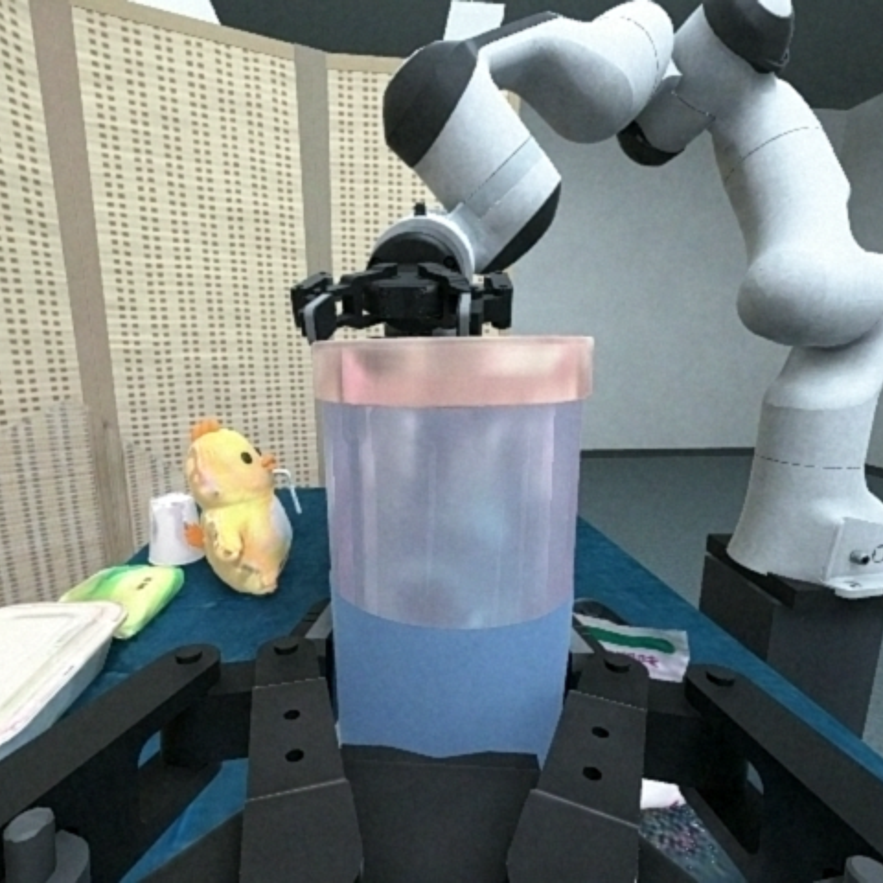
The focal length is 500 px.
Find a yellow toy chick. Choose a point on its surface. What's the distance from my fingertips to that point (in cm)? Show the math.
Where the fingertips would meet: at (442, 624), depth: about 14.5 cm
Yellow toy chick: at (230, 539), depth: about 55.1 cm
Forward = object depth - fingertip depth = 55.1 - 14.5 = 40.6 cm
Right of the fingertips: about -21.8 cm
Down from the fingertips: about 5.6 cm
Total distance = sqrt(forward^2 + right^2 + down^2) = sqrt(40.6^2 + (-21.8)^2 + 5.6^2) = 46.4 cm
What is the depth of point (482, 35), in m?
0.442
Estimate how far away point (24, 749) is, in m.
0.075
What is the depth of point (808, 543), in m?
0.589
